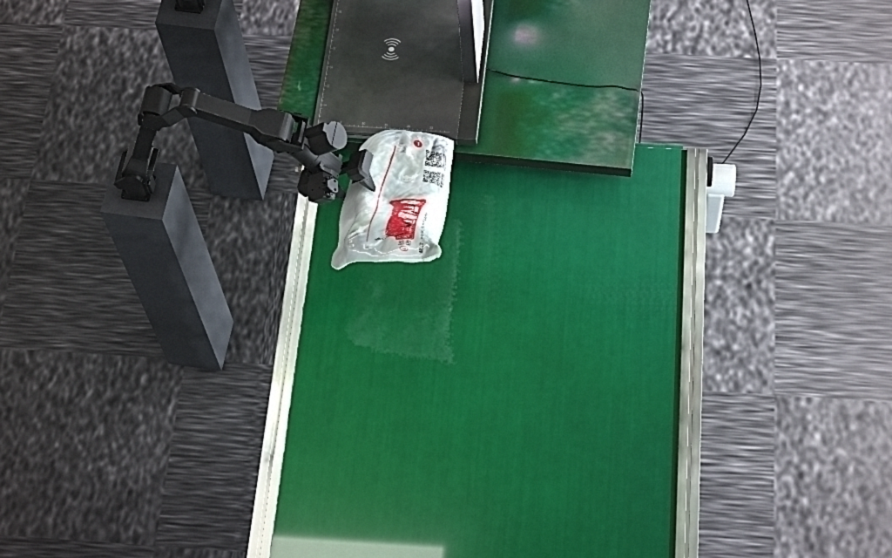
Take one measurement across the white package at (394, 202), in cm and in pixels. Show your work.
Actual span ≈ 21.4 cm
Endpoints: (346, 196), (446, 209)
Span in the image = √((446 − 346)² + (209 − 196)²) = 101 px
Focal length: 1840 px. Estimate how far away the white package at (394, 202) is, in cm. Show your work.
Distance from the camera = focal length × actual span ÷ span in the image = 1840 × 21.4 ÷ 101 = 389.9 cm
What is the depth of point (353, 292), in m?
3.965
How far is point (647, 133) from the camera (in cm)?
494.9
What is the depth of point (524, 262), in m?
3.978
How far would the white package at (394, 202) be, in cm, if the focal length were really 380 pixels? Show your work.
Distance from the camera = focal length × actual span ÷ span in the image = 380 × 21.4 ÷ 101 = 80.5 cm
